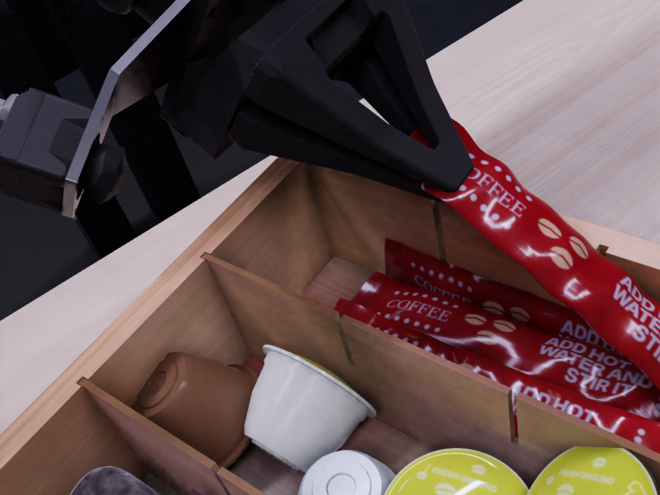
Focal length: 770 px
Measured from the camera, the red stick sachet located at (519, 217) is 265 mm away.
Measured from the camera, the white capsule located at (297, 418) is 290 mm away.
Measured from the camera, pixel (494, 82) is 484 mm away.
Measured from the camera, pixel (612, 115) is 440 mm away.
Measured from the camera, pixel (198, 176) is 1081 mm away.
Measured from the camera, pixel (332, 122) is 247 mm away.
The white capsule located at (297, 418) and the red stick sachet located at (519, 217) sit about 110 mm from each other.
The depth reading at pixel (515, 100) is 467 mm.
